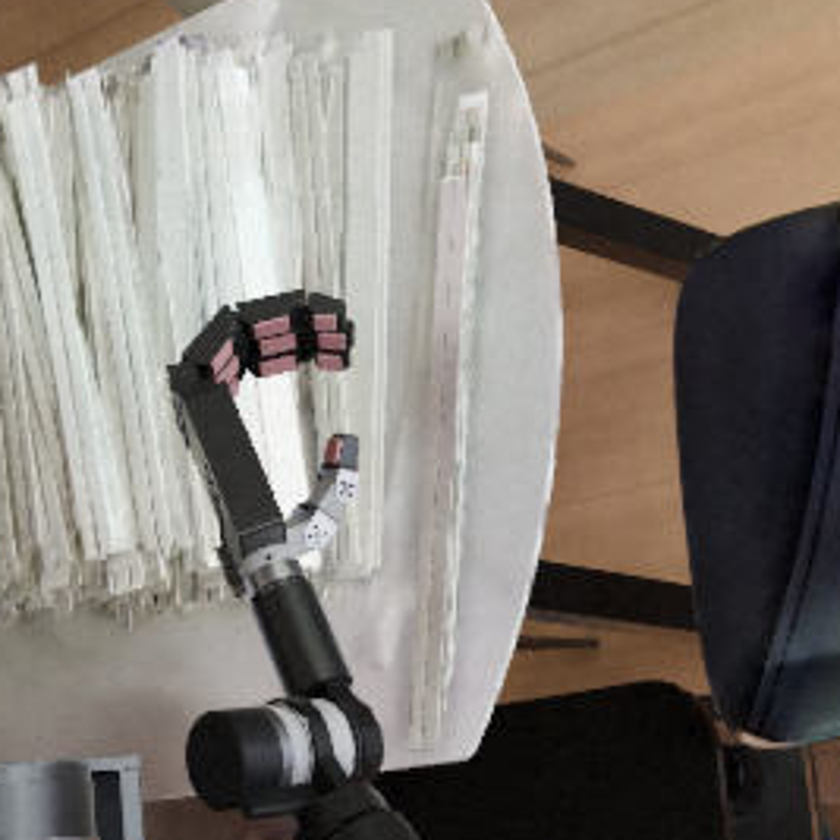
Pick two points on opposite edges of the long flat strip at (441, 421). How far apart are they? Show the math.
Physical span ~ 50.4 cm
Endpoints: (421, 751), (457, 176)
Span in the image = sqrt((457 - 421)**2 + (751 - 176)**2) = 576 px
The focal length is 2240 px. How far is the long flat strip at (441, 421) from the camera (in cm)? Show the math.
Depth = focal length * physical span / span in the image = 2240 * 50.4 / 576 = 196.0 cm
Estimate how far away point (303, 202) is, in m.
2.153
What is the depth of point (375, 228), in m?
2.093
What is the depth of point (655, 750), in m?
2.155
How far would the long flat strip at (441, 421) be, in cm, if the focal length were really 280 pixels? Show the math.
Depth = focal length * physical span / span in the image = 280 * 50.4 / 576 = 24.5 cm
